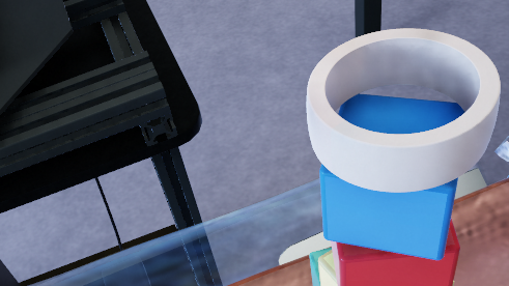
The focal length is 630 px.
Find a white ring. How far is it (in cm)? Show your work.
Position in the image: (449, 146)
Edges: (307, 110), (498, 110)
Apparent size = 498 − 307 = 191 px
True size ≈ 3.9 cm
Distance = focal length × true size ÷ apparent size = 630 × 3.9 ÷ 191 = 12.9 cm
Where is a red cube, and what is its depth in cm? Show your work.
Position in the image: (364, 277)
Edges: (336, 278), (458, 259)
Apparent size = √((458 − 336)² + (278 − 259)²) = 123 px
True size ≈ 3.2 cm
Distance = focal length × true size ÷ apparent size = 630 × 3.2 ÷ 123 = 16.4 cm
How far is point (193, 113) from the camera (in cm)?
39.5
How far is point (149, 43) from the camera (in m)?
0.453
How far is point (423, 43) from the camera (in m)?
0.150
